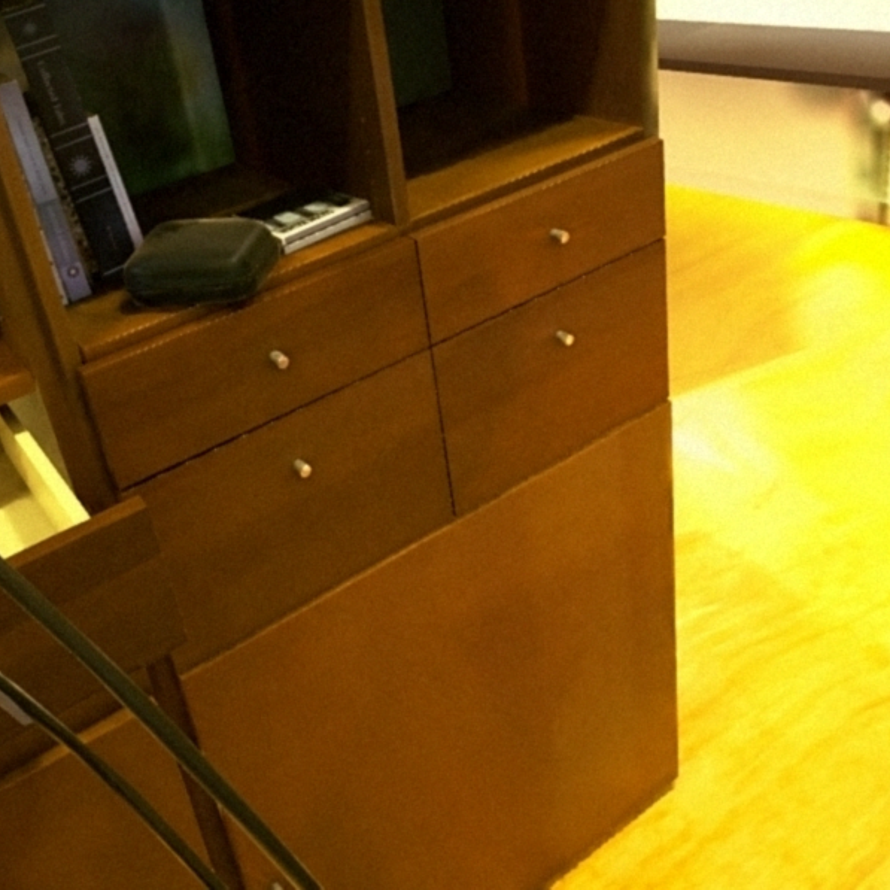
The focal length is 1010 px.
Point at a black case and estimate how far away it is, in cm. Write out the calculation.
Location: (231, 261)
Edge pixels: (125, 266), (280, 256)
Span in pixels = sqrt((280 - 125)^2 + (266 - 256)^2) = 155 px
Real span: about 14.2 cm
Distance = focal length * real span / span in pixels = 1010 * 14.2 / 155 = 92.5 cm
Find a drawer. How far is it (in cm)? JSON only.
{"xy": [282, 531], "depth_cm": 102.0}
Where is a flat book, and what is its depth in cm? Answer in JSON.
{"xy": [283, 221], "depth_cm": 101.7}
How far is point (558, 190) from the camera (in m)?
1.08
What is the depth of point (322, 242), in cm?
99.8
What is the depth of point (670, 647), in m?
1.48
